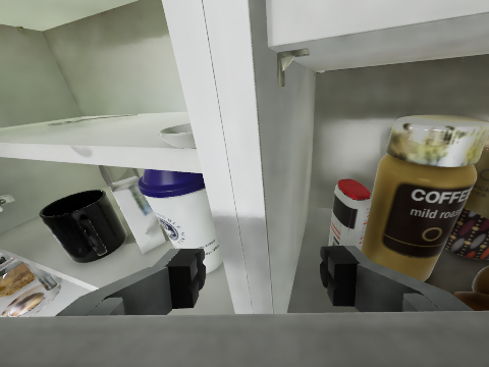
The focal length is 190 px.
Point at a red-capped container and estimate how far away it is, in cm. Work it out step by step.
Pixel: (346, 228)
Edges: (332, 210), (368, 216)
Span in the image = sqrt((368 - 332)^2 + (216 - 210)^2) = 36 px
True span ≈ 4.2 cm
Depth = focal length * true span / span in the image = 190 * 4.2 / 36 = 22.2 cm
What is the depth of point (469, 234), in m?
0.246
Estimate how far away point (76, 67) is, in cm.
43.4
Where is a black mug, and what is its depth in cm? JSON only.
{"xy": [80, 237], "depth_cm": 27.9}
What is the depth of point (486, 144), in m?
0.220
